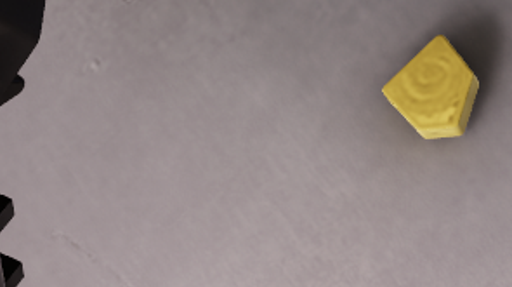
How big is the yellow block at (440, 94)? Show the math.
True size ≈ 4.1 cm
Edges: (409, 61), (466, 121)
Size in the image = sqrt((466 - 409)^2 + (121 - 61)^2) = 83 px
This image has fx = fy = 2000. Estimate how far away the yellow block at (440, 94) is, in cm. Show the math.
Depth = focal length * true size / size in the image = 2000 * 4.1 / 83 = 98.8 cm
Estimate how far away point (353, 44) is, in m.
1.01
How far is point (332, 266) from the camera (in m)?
0.99
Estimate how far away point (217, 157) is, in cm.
101.5
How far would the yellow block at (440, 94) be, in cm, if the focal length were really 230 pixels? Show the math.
Depth = focal length * true size / size in the image = 230 * 4.1 / 83 = 11.4 cm
